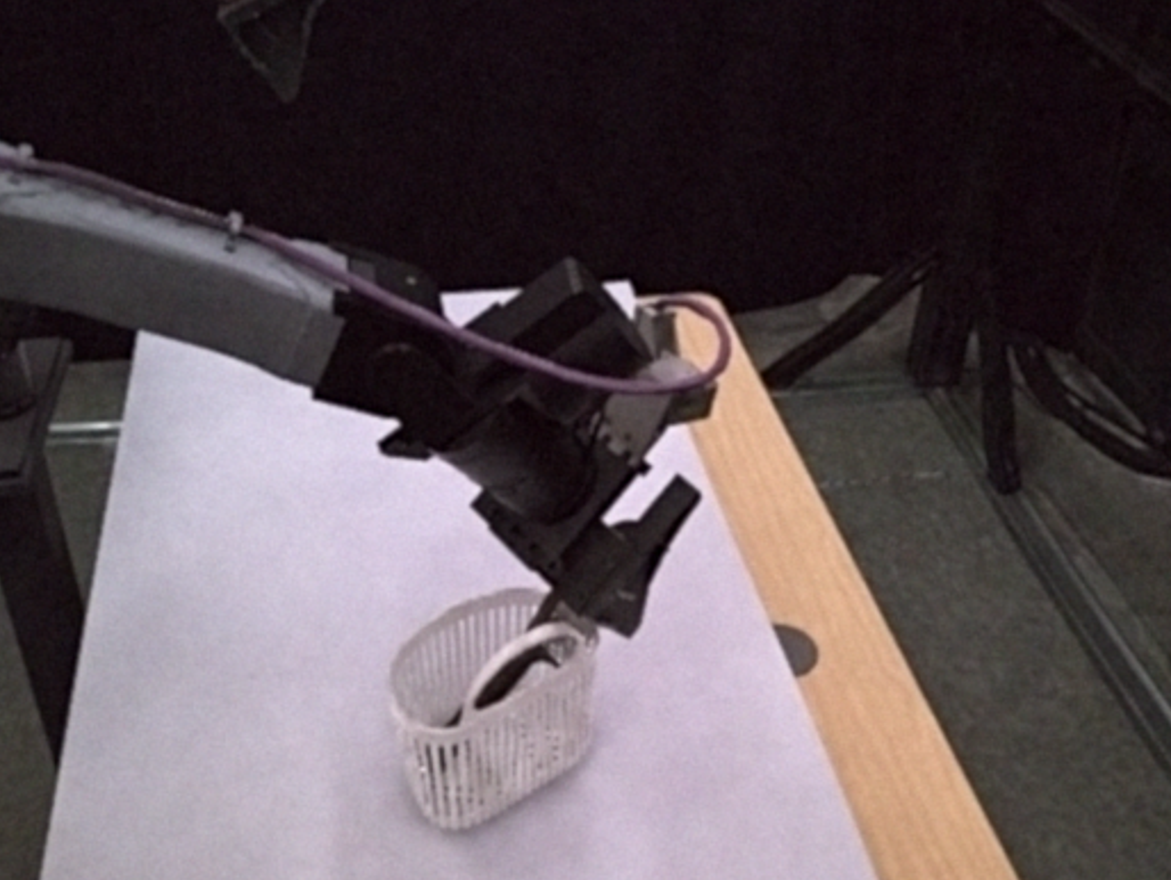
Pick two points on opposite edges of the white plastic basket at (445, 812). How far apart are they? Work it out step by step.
True size ~ 13.1 cm
Edge pixels: (476, 595), (525, 795)
Size in pixels = sqrt((525 - 476)**2 + (795 - 595)**2) = 206 px
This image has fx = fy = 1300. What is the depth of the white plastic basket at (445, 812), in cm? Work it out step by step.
Depth = focal length * true size / size in pixels = 1300 * 13.1 / 206 = 82.7 cm
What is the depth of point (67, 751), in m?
0.849
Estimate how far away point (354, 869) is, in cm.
78.6
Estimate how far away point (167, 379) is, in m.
1.211
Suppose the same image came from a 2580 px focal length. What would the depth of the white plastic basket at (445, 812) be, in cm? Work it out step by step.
Depth = focal length * true size / size in pixels = 2580 * 13.1 / 206 = 164.1 cm
